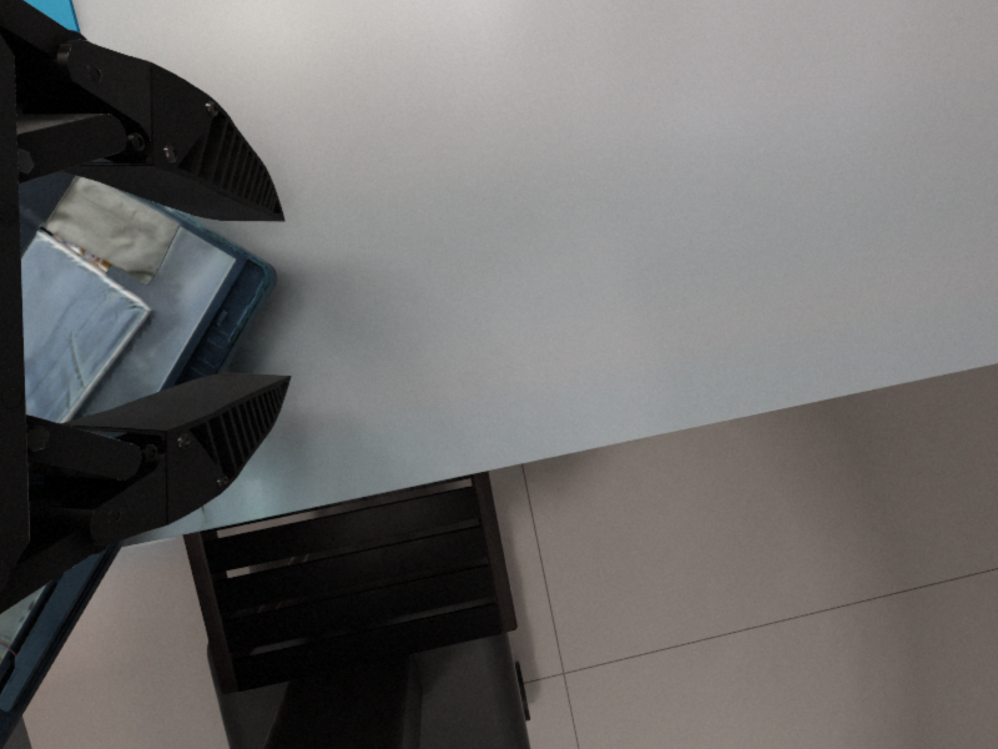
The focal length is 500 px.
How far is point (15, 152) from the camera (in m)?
0.066
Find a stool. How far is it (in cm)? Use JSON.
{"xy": [226, 594], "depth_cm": 56.5}
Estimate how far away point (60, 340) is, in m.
0.175
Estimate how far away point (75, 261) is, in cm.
17.4
